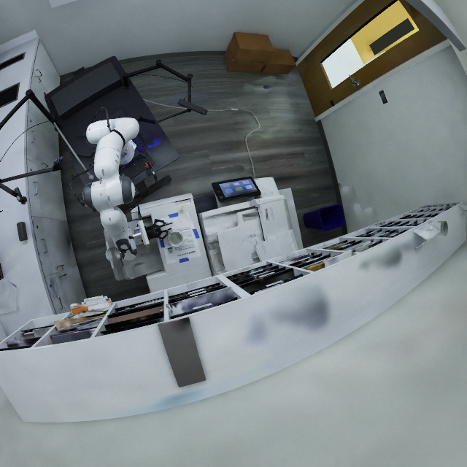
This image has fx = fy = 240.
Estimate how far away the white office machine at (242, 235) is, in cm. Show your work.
True size ≈ 54.7 cm
Edge pixels: (207, 244), (291, 223)
Apparent size = √((291 − 207)² + (244 − 223)²) = 87 px
Distance = focal length × true size / apparent size = 240 × 54.7 / 87 = 150.9 cm
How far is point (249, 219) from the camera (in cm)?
143.4
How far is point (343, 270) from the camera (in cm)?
80.7
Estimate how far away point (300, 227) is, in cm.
282.6
